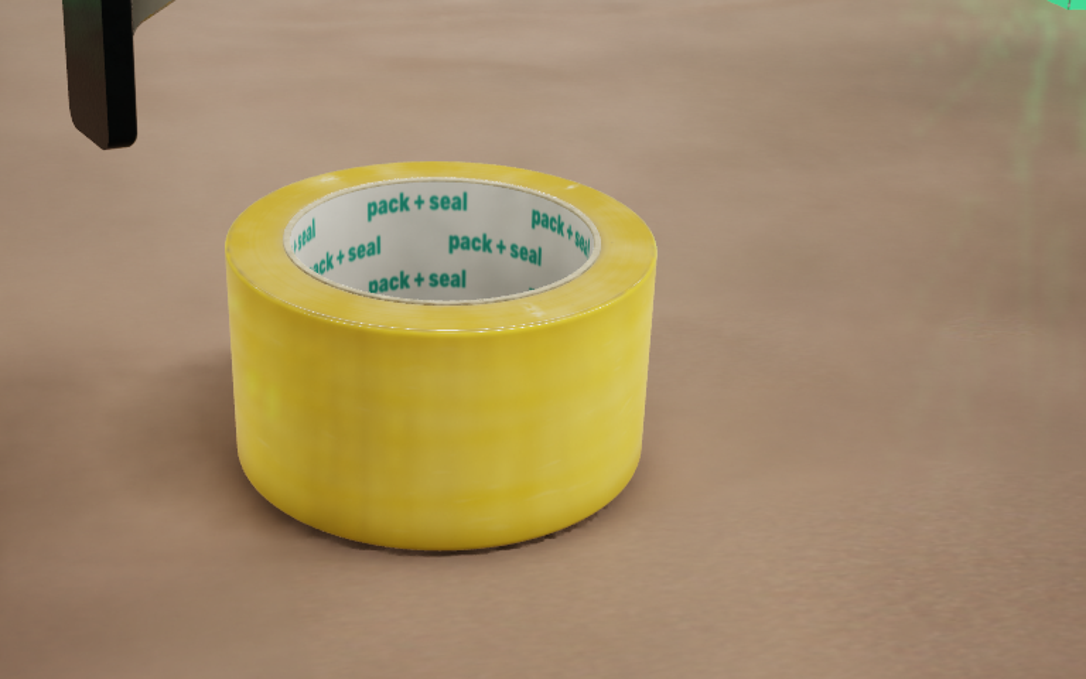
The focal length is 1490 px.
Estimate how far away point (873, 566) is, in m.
0.358
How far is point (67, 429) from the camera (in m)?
0.399
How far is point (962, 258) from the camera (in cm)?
52.6
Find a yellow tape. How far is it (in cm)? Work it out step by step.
Location: (454, 371)
Edges: (231, 355), (649, 355)
Size in the image = 649 - 231 = 418 px
True size ≈ 10.1 cm
Depth = focal length * true size / size in the image = 1490 * 10.1 / 418 = 36.0 cm
